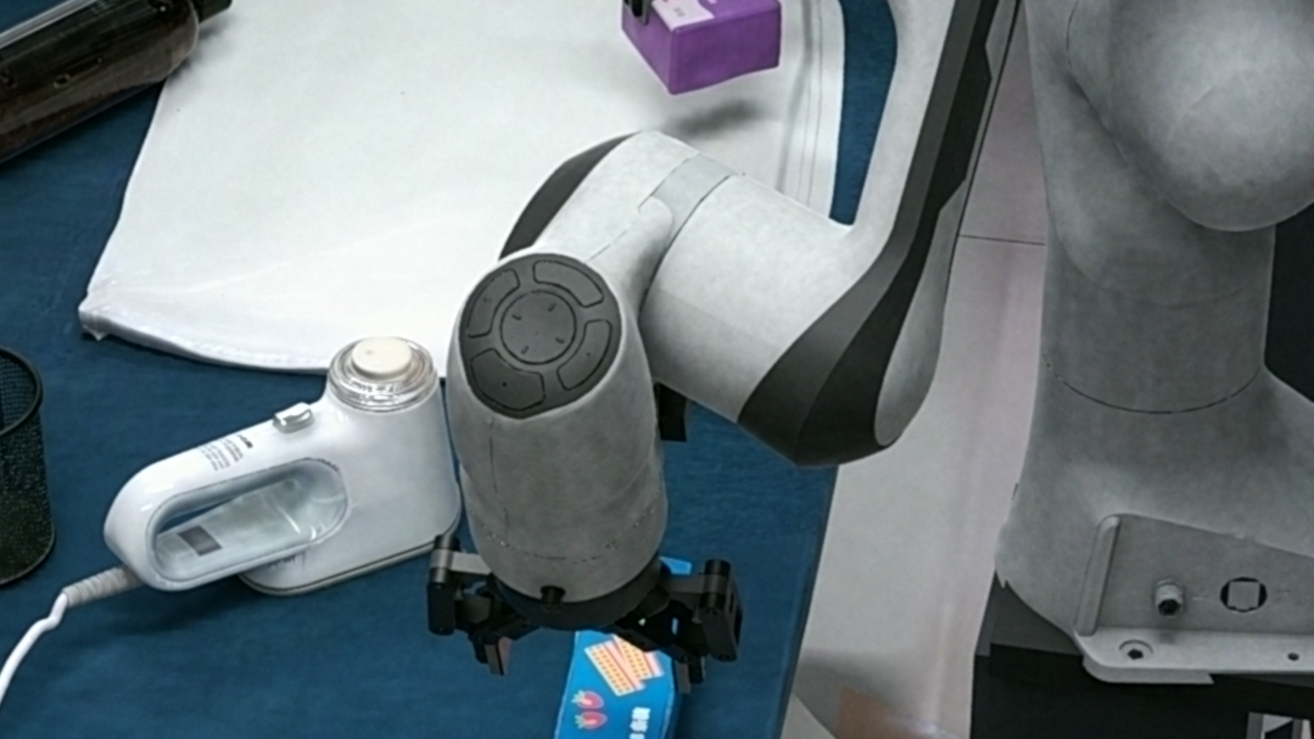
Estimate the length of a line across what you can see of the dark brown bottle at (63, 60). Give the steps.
Real size: about 6.5 cm
Opposite edges: (40, 12), (91, 115)
Size in pixels = sqrt((91 - 40)^2 + (115 - 12)^2) = 115 px
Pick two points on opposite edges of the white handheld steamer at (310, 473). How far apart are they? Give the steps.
Real size: about 18.9 cm
Opposite edges: (105, 542), (446, 428)
Size in pixels = sqrt((446 - 105)^2 + (542 - 428)^2) = 360 px
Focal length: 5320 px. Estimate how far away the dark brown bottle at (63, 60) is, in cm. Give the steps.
Depth = focal length * real size / size in pixels = 5320 * 6.5 / 115 = 300.7 cm
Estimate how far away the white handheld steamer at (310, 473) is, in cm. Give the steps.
Depth = focal length * real size / size in pixels = 5320 * 18.9 / 360 = 279.3 cm
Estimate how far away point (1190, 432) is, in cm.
259.1
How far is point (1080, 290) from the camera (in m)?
2.559
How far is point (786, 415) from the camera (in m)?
2.235
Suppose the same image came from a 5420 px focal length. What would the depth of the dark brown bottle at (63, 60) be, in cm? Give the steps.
Depth = focal length * real size / size in pixels = 5420 * 6.5 / 115 = 306.3 cm
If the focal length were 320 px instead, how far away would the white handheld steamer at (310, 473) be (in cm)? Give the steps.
Depth = focal length * real size / size in pixels = 320 * 18.9 / 360 = 16.8 cm
